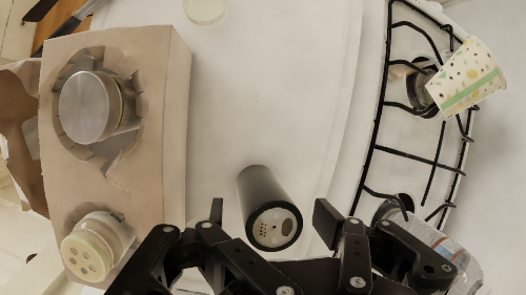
The stove grate at (x=382, y=96) — depth?
25.2 centimetres
How wide is the black cylinder at (x=285, y=222), so I know how far to open the claw?
3.7 centimetres
